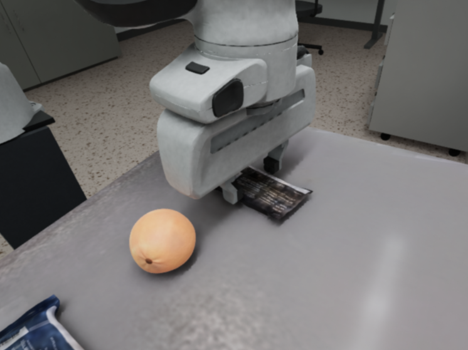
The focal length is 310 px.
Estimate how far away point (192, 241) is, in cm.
28.9
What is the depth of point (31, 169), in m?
0.519
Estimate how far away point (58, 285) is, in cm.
28.9
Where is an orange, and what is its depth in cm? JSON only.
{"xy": [148, 238], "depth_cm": 26.6}
